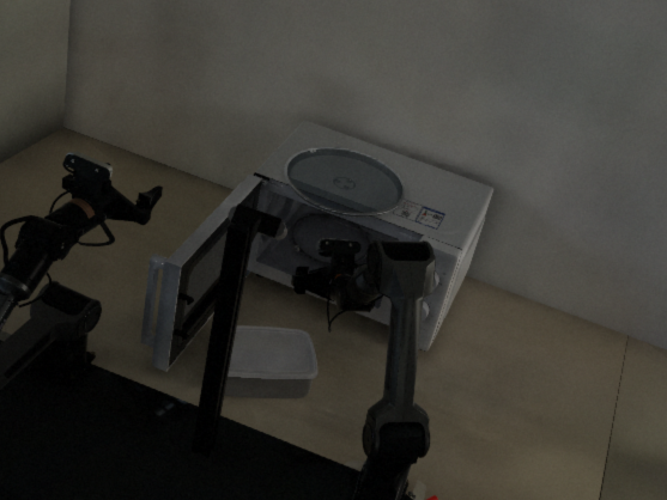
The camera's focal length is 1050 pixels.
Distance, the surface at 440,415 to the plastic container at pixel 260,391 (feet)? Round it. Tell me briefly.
Best guess: 1 ft.
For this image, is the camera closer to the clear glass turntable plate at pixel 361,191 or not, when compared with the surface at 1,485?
No.
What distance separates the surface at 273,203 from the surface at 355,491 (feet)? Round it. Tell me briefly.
Best guess: 2 ft.
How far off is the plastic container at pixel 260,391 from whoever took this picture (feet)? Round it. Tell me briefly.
The plastic container at pixel 260,391 sits about 6 ft away.
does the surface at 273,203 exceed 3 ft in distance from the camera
Yes.
